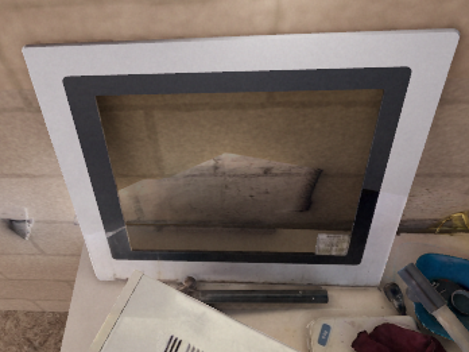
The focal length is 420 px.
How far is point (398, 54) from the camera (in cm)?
57.5
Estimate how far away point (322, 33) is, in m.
0.574
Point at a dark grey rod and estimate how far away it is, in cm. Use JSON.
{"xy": [189, 290], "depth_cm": 89.0}
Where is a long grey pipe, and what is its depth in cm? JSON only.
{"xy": [445, 317], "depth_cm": 56.1}
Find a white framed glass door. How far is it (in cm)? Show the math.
Position in the image: (262, 207)
Endpoints: (62, 171), (420, 157)
Apparent size = √((420 − 62)² + (171 − 157)²) = 358 px
Actual size ≈ 60.3 cm
Distance = focal length × actual size / apparent size = 420 × 60.3 / 358 = 70.7 cm
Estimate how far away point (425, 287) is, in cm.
58.1
